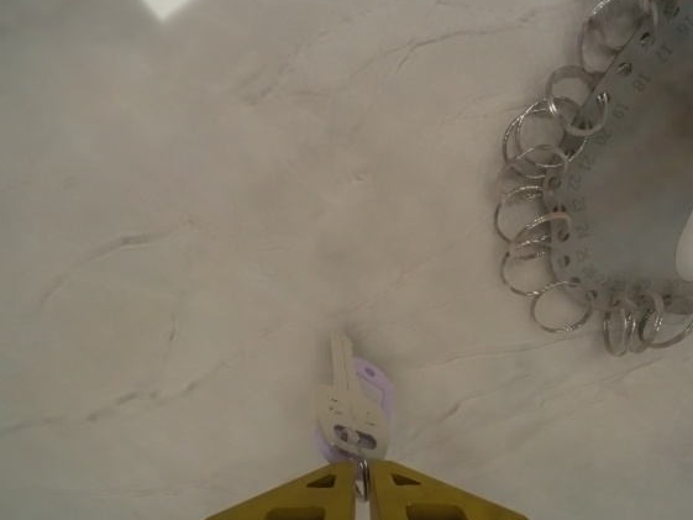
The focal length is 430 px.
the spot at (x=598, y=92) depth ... 5.3 inches.
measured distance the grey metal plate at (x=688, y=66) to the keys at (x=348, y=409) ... 5.8 inches.
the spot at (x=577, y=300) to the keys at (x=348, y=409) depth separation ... 1.5 inches.
